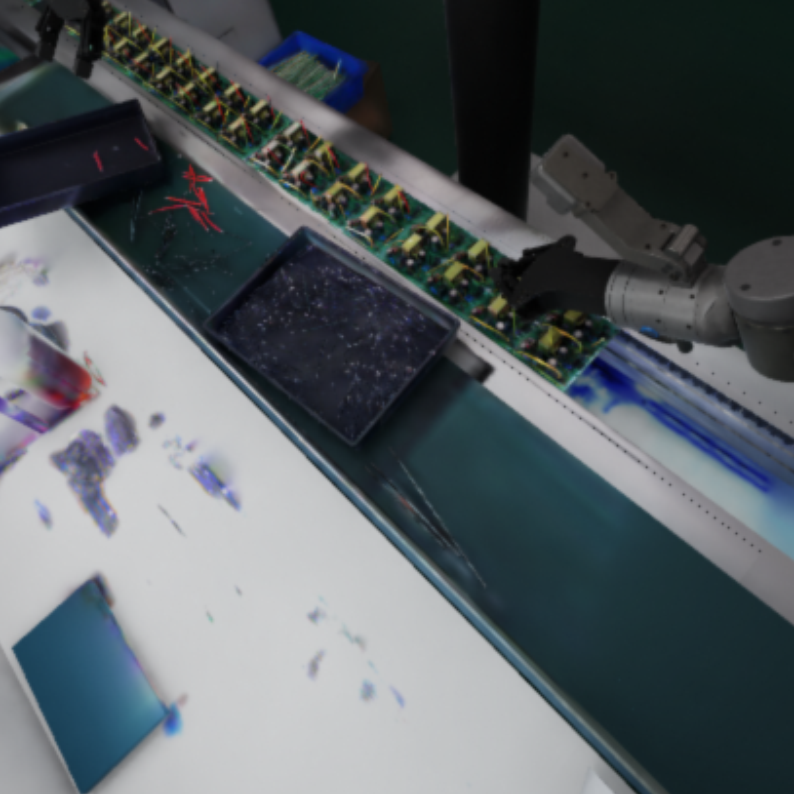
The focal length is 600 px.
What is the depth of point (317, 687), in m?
0.576
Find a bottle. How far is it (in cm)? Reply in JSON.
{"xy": [18, 361], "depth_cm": 67.6}
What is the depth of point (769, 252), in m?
0.378
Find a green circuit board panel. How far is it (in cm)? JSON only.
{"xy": [190, 92], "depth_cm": 90.6}
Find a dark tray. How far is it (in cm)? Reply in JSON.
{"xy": [303, 238], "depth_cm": 71.0}
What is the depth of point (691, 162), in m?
1.655
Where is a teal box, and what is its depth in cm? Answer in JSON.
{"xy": [75, 705], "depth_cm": 59.7}
